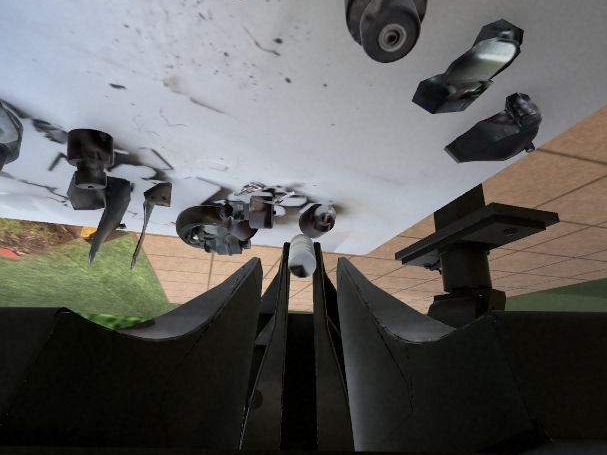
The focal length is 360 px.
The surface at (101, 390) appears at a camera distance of 40 millimeters.
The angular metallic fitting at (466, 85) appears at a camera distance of 202 millimeters.
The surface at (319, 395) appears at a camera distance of 179 millimeters.
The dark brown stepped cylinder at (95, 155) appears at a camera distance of 284 millimeters.
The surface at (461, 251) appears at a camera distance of 484 millimeters.
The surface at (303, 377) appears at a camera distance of 213 millimeters.
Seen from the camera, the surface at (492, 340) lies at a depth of 31 millimeters.
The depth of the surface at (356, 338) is 101 millimeters.
